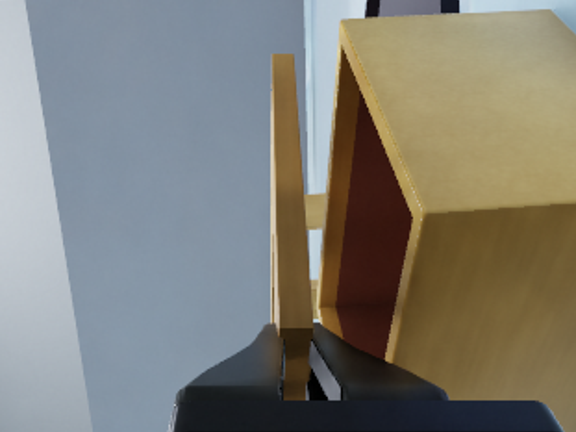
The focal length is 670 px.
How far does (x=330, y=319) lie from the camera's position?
345mm

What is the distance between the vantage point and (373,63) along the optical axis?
23.3 cm

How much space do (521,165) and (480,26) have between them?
9.0 centimetres

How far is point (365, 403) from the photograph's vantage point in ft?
0.376

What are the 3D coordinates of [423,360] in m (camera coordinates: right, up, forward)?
(0.043, -0.046, 0.209)

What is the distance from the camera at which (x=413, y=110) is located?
0.689 feet

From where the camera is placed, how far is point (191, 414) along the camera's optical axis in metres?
0.111

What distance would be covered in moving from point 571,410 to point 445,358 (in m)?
0.066

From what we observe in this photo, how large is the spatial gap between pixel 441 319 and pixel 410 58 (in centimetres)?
9.3

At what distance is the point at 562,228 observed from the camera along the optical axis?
18.1cm

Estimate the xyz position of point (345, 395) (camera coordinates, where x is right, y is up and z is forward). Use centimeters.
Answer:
(1.1, -3.3, 12.0)

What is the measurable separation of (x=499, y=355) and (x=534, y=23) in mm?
127

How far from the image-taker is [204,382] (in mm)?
123

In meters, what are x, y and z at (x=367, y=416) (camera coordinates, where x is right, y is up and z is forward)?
(0.014, -0.034, 0.111)

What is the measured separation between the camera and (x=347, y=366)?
0.453 ft

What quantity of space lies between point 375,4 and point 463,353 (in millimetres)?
362

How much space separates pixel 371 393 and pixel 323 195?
514 millimetres

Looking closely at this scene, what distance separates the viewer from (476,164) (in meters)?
0.188
